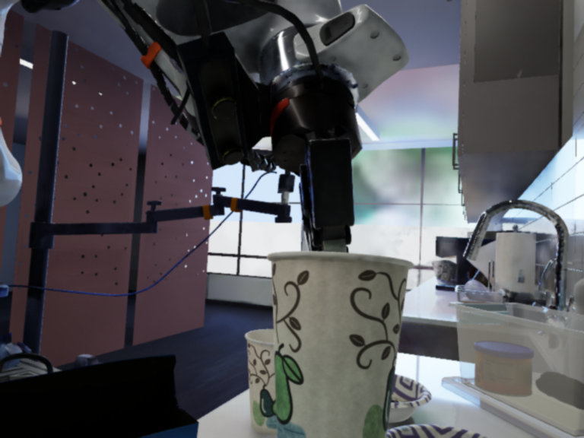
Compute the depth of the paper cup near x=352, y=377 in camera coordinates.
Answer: Around 21.5 centimeters.
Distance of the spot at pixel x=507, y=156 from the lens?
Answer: Around 166.3 centimeters.
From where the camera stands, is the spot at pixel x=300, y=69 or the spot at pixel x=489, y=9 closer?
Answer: The spot at pixel x=300, y=69.
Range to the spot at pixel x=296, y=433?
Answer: Around 21.9 centimeters.
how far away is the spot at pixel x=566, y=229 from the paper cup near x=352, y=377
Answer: Around 110.9 centimeters.
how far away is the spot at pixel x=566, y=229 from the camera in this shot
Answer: Around 109.1 centimeters.
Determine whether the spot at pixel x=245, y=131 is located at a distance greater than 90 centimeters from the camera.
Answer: No.
